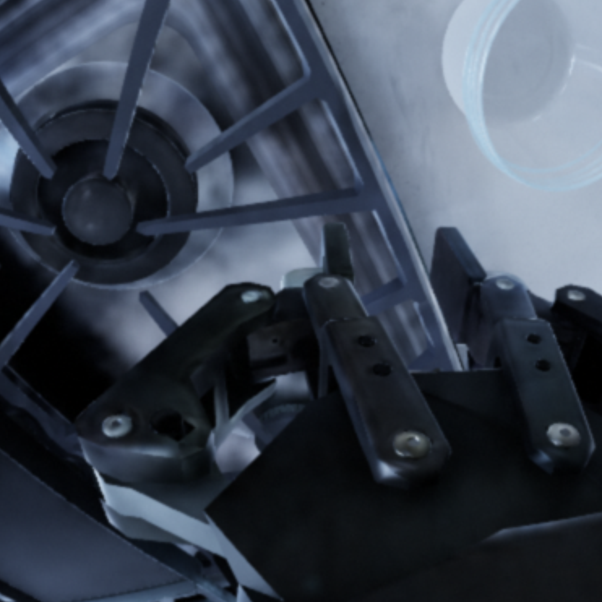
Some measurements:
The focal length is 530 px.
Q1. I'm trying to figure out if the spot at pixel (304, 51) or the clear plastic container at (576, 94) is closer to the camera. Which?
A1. It looks like the spot at pixel (304, 51) is nearer.

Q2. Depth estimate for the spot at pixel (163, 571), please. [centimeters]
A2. Around 43.3 cm.

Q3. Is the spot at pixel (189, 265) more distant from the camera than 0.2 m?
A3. yes

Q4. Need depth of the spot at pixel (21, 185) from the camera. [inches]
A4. I'd say 10.6 in.

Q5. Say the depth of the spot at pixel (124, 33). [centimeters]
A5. It's about 25.7 cm away.

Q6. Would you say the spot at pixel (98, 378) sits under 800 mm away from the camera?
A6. yes

